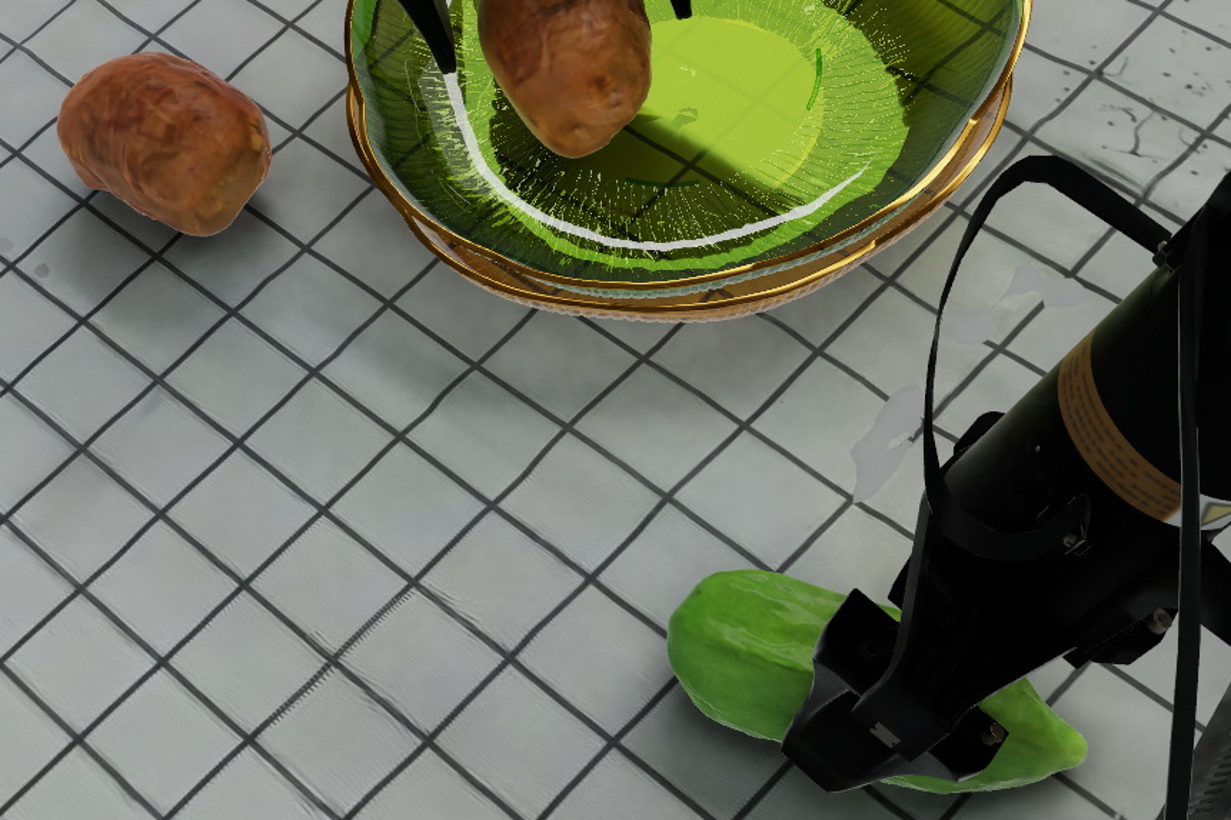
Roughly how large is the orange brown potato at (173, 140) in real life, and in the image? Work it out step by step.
True size ≈ 8.4 cm
Opposite edges: (71, 89), (260, 184)
Size in the image = √((260 - 71)² + (184 - 89)²) = 212 px
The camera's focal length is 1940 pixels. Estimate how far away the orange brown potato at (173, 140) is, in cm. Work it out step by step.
Distance = focal length × true size / size in the image = 1940 × 8.4 / 212 = 76.9 cm
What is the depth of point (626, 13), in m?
0.692
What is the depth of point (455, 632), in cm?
65.8
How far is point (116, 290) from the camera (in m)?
0.767
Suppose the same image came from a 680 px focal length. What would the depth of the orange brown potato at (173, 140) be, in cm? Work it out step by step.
Distance = focal length × true size / size in the image = 680 × 8.4 / 212 = 26.9 cm
